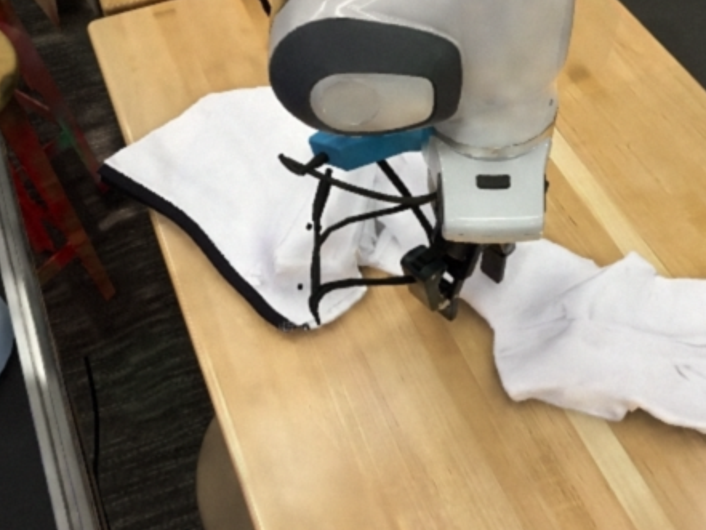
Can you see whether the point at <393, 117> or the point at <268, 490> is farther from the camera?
the point at <268, 490>
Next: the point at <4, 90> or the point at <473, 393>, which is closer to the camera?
the point at <473, 393>
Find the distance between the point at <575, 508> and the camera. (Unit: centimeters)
approx. 64 cm
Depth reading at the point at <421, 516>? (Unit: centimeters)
approx. 64 cm
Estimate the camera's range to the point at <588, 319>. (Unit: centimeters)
approx. 69 cm
